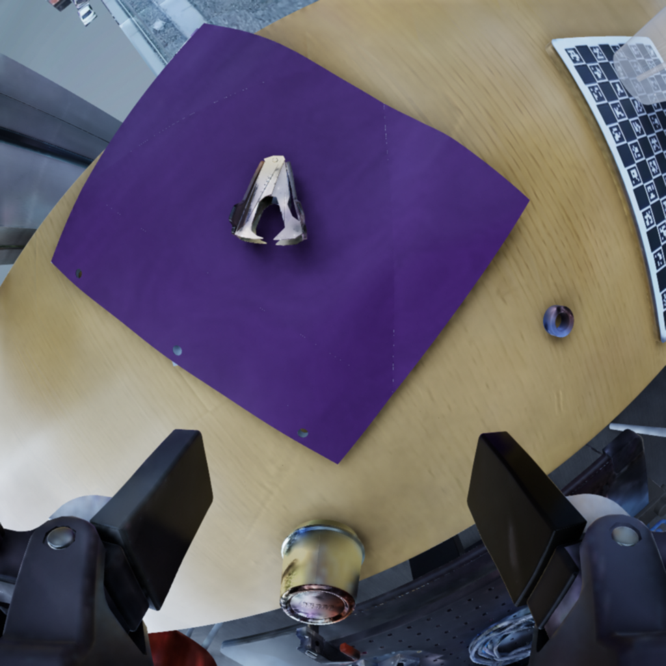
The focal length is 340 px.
the staple remover distance from viewpoint:
18.6 centimetres
end effector lateral offset to the purple folder at [364, 198]:
1.9 centimetres right
remaining stroke from fingertips to the spot at [402, 377]:
14.8 centimetres
